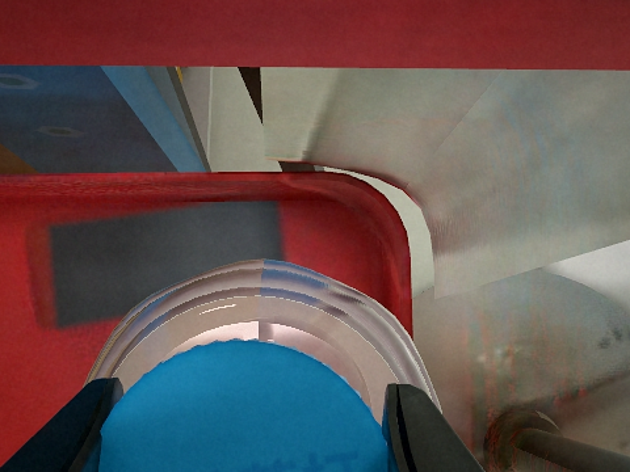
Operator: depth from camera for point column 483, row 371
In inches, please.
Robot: 37 inches
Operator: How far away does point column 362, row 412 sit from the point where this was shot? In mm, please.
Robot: 88 millimeters
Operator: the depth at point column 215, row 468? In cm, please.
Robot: 9 centimeters
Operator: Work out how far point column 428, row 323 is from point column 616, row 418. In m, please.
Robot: 0.22 meters
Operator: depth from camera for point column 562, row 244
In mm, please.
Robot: 157 millimeters
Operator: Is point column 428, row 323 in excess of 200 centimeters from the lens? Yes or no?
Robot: No
